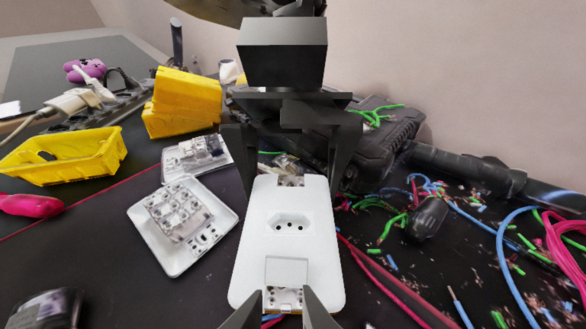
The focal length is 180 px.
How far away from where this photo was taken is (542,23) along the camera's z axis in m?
0.183

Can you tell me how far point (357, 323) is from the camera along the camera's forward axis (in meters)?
0.149

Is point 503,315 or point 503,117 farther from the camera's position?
point 503,117

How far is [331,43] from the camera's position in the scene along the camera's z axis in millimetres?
338

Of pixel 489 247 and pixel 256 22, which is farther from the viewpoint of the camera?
pixel 489 247

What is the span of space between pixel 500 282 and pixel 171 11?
1078 millimetres

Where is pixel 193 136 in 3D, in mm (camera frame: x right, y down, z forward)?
(-183, -51, 336)

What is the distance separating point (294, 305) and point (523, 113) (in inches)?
13.19

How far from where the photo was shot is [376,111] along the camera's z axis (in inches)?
10.91

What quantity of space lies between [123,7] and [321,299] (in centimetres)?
167.3

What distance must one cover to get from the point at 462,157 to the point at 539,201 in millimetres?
84

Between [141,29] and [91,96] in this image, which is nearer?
[91,96]

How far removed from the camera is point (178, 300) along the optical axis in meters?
0.160

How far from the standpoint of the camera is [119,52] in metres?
0.777

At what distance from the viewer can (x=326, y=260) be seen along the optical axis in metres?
0.132

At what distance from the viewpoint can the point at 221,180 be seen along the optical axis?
25.7 centimetres

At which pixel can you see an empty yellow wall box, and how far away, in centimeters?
(72, 151), 28.3 centimeters

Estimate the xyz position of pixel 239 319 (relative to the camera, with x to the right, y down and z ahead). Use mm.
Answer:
(-18, 52, 61)

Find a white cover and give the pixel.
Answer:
(282, 266)
